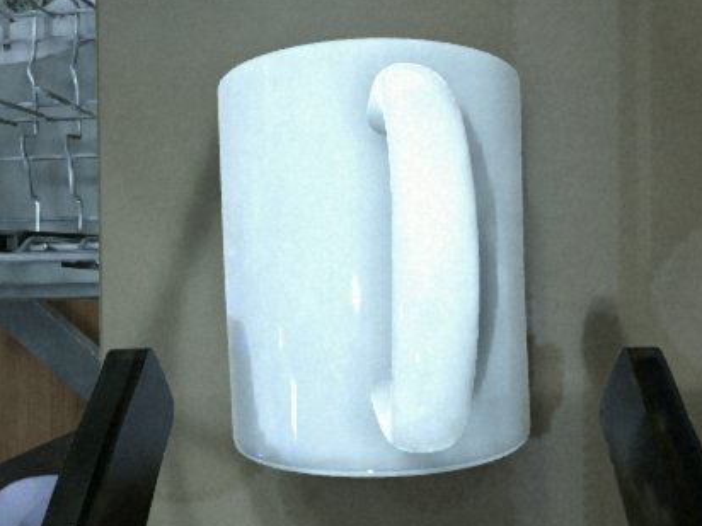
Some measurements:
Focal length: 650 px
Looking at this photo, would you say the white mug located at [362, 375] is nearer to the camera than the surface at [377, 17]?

Yep.

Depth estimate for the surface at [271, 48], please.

22.6 centimeters.

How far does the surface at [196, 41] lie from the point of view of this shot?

23.0 centimeters.

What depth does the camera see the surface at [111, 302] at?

23.3 centimeters.

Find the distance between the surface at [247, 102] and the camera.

15.4 centimeters.

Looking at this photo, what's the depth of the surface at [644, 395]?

10.6 centimeters.

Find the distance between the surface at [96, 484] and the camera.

9.9 centimeters.

